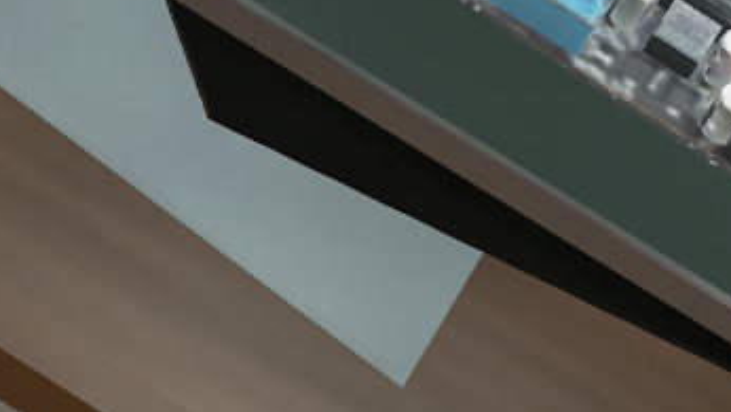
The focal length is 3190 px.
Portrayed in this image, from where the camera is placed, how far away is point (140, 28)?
0.609 m

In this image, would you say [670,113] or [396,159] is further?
[396,159]

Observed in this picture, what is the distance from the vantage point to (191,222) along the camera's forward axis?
1.939 ft

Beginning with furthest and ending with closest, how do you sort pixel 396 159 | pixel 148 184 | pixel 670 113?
pixel 148 184
pixel 396 159
pixel 670 113

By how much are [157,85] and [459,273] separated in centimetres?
6.7

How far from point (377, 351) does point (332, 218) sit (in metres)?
0.029

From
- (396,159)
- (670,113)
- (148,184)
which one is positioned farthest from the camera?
(148,184)

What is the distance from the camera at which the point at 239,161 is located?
1.968 ft

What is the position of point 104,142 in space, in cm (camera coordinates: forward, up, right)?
(59.4, 1.2, -4.9)

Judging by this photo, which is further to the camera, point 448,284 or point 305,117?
point 448,284

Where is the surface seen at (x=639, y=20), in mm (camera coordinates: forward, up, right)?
(505, 29, 43)

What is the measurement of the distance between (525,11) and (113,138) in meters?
0.120

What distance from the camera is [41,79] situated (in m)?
0.597

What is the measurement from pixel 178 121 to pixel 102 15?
0.026 m

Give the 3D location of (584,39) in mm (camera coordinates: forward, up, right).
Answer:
(498, 26, 34)

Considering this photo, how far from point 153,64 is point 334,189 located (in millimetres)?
42

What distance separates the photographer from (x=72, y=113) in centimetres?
59.5

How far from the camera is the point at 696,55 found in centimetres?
50.2

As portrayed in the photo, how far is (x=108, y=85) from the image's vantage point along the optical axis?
0.600 metres

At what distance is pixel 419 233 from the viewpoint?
23.74 inches

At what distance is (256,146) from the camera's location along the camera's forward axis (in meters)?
0.603
